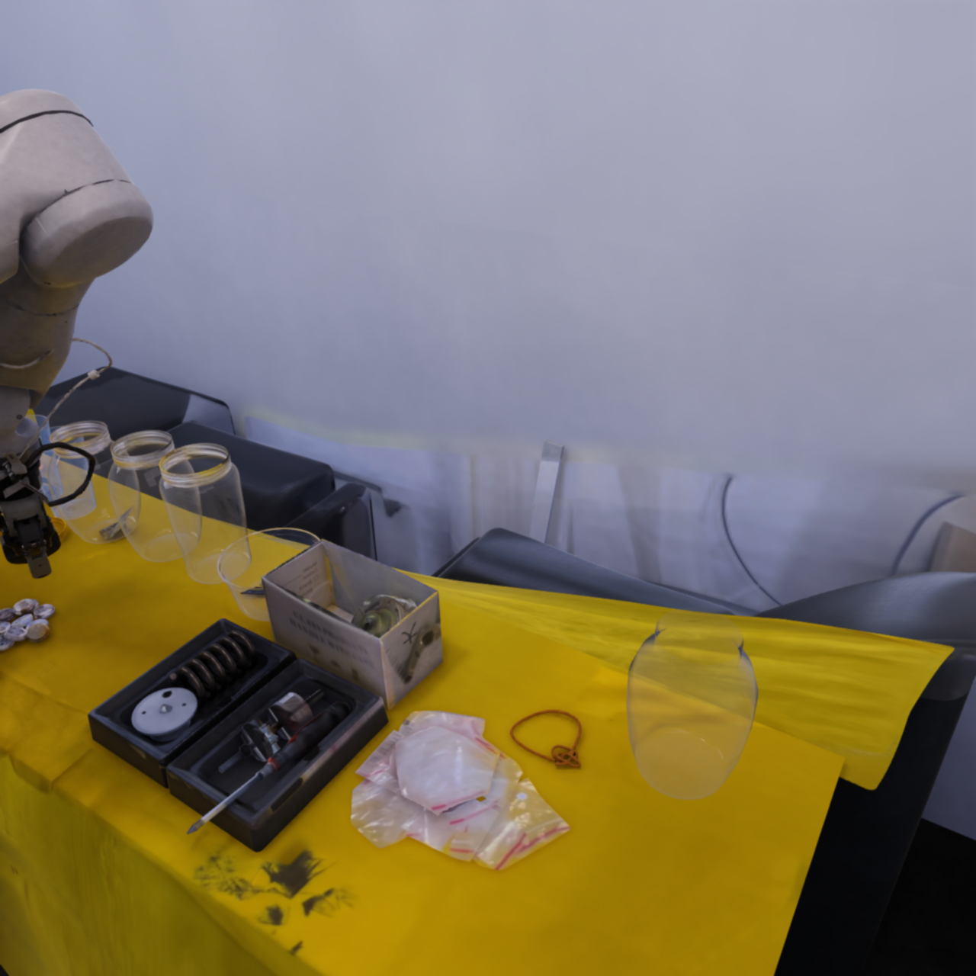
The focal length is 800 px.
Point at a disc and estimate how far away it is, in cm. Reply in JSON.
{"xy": [174, 705], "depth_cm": 86.5}
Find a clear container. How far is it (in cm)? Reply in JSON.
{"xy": [701, 662], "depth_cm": 81.7}
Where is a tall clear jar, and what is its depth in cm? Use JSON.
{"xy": [200, 529], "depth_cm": 104.0}
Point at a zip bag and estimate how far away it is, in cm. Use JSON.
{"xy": [457, 836], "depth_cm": 74.4}
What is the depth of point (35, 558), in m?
0.916
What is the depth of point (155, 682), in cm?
89.7
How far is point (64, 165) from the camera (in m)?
0.560
